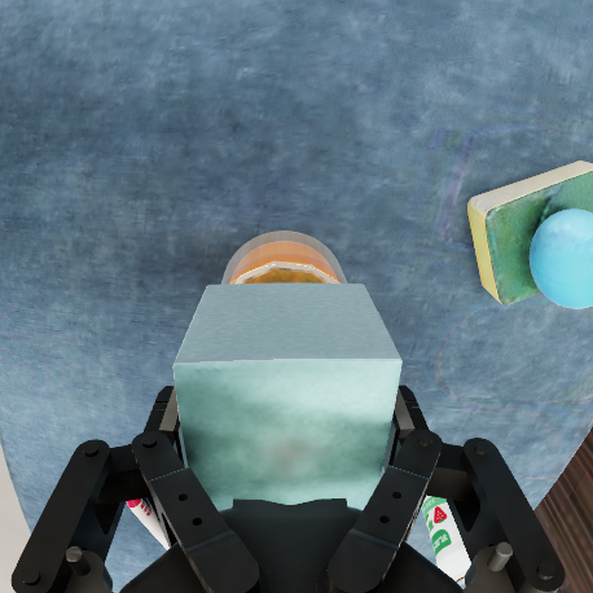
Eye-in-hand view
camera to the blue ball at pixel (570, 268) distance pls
The depth is 8.1 inches.
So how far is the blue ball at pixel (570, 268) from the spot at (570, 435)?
Looks like 10.4 inches.
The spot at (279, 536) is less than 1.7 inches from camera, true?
no
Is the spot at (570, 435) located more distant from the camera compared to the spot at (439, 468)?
yes
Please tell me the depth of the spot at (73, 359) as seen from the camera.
Close to 12.1 inches.
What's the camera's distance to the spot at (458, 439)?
14.1 inches from the camera.
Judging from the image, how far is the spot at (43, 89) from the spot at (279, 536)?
Roughly 11.3 inches.
